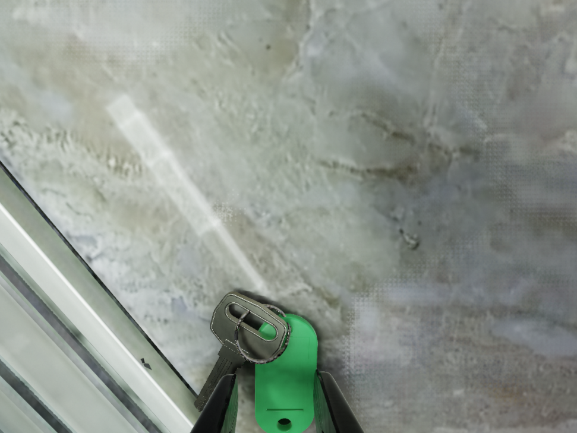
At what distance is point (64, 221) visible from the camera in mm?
90

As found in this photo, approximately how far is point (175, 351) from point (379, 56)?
0.120 meters

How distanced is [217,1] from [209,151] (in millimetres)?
41

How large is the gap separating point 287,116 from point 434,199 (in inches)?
2.16

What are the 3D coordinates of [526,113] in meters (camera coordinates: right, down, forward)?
(0.074, -0.032, 0.087)

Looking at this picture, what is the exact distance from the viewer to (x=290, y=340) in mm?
96

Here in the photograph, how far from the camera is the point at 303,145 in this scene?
0.285 feet

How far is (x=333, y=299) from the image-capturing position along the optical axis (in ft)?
0.319

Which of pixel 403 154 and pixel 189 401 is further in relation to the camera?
pixel 189 401

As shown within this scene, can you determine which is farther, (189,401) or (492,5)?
(189,401)

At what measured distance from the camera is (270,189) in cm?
8.9

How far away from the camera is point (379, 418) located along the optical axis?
0.108 metres

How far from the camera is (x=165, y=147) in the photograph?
8.6 cm

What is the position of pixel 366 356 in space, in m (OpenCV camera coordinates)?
(0.029, 0.052, 0.102)

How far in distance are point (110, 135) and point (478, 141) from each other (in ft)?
0.377

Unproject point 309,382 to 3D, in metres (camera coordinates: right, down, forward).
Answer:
(0.008, 0.060, 0.099)

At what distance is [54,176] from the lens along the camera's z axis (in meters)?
0.087

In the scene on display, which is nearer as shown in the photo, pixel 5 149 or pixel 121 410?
pixel 5 149

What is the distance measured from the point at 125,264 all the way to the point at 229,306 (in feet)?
0.124

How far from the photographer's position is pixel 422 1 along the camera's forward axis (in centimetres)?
8.0

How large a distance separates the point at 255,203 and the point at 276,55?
0.044 m
